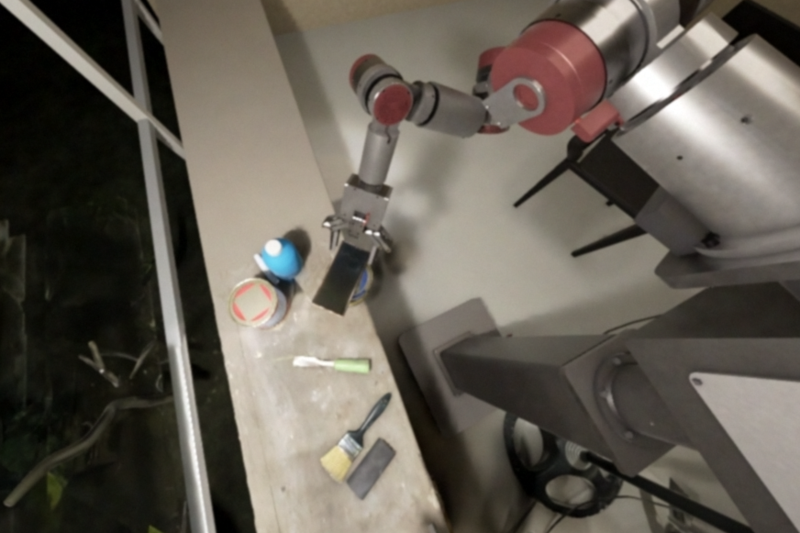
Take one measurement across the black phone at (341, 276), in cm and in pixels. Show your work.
Physical size ~ 16.2 cm
Edge pixels: (327, 310), (356, 245)
Apparent size = sqrt((356 - 327)**2 + (310 - 245)**2) = 71 px
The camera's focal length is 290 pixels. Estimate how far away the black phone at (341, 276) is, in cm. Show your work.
Depth = focal length * physical size / apparent size = 290 * 16.2 / 71 = 66.2 cm
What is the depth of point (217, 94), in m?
0.997
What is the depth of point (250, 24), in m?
1.119
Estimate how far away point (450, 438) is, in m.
1.168
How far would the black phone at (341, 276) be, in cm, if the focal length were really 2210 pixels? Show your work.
Depth = focal length * physical size / apparent size = 2210 * 16.2 / 71 = 504.3 cm
